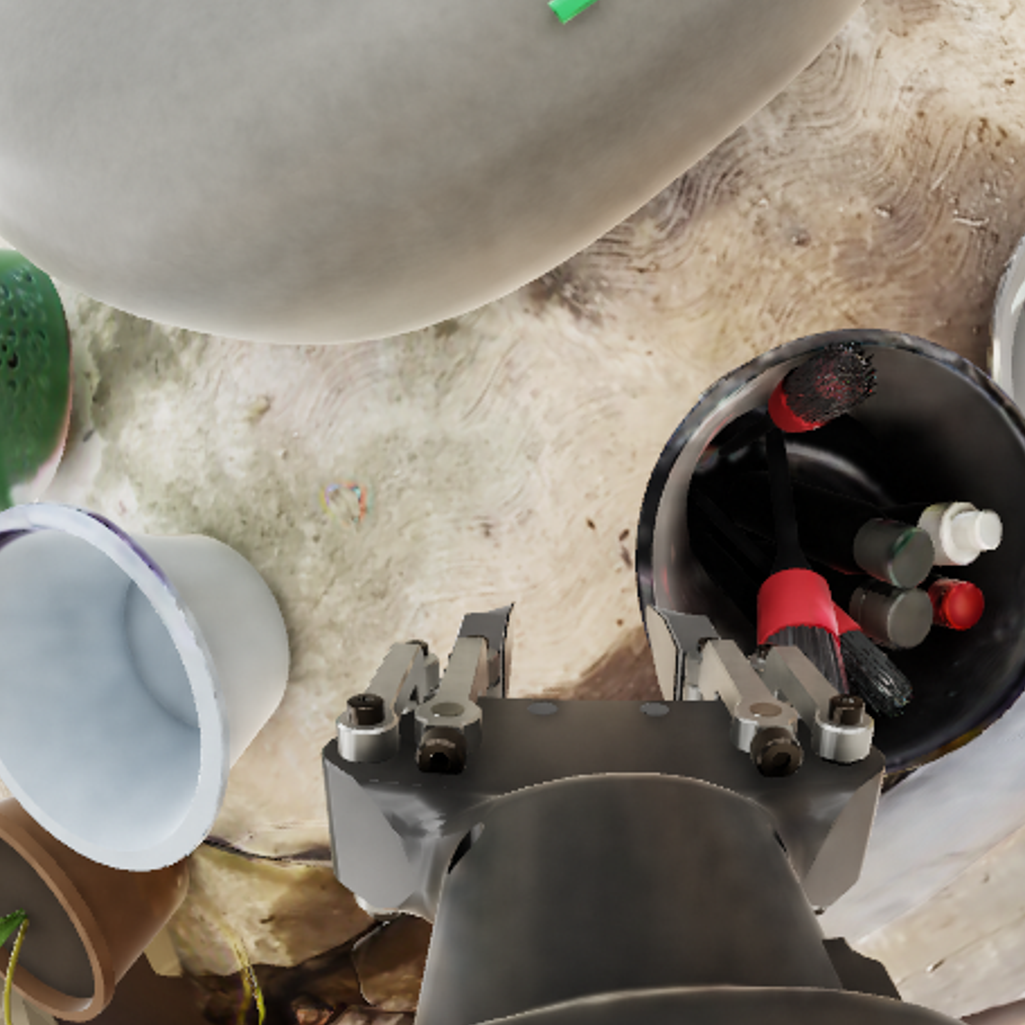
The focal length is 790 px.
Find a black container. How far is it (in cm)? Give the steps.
Location: (825, 544)
Edges: (818, 560), (840, 493)
Size in pixels = sqrt((840 - 818)**2 + (560 - 493)**2) = 71 px
Actual size ~ 3.2 cm
Distance = focal length * actual size / size in pixels = 790 * 3.2 / 71 = 35.6 cm
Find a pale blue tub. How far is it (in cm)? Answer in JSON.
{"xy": [64, 604], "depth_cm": 46.7}
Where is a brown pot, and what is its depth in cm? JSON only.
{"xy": [57, 965], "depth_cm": 42.9}
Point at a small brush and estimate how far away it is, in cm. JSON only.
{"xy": [809, 406], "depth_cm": 26.9}
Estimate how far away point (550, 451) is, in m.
0.465
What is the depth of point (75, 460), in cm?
53.1
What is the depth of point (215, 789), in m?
0.362
